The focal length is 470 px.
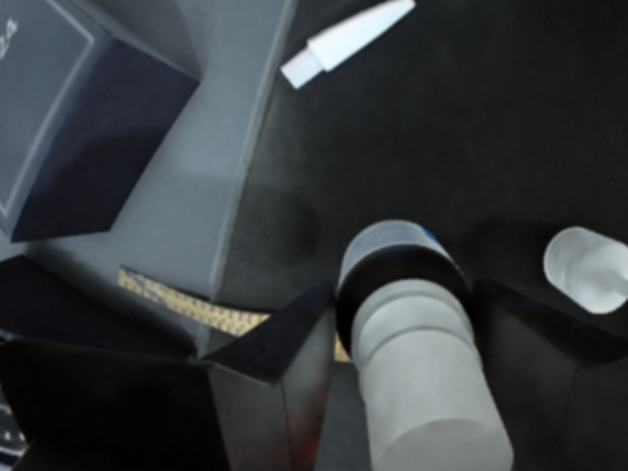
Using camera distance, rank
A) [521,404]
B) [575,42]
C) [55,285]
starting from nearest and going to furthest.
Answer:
[521,404] < [575,42] < [55,285]

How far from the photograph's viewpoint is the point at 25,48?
0.470 feet

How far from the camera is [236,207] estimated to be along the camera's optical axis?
0.19 meters

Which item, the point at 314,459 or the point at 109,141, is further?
the point at 109,141

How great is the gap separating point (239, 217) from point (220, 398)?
0.15m

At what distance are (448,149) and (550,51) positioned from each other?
0.207 feet

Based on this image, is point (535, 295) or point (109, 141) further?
point (535, 295)

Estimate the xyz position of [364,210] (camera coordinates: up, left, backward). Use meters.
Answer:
(0.010, -0.021, -0.188)

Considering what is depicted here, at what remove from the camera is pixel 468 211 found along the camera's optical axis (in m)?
0.18

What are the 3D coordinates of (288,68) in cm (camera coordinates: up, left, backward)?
(6.6, 1.1, -17.7)

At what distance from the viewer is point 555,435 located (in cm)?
6.5

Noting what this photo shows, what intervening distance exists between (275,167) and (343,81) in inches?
1.75

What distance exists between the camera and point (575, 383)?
6.0cm

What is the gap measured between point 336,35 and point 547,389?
15.0 centimetres

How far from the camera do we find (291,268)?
196 mm

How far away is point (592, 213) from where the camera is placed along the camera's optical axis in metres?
0.18

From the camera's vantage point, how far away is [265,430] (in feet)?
0.19
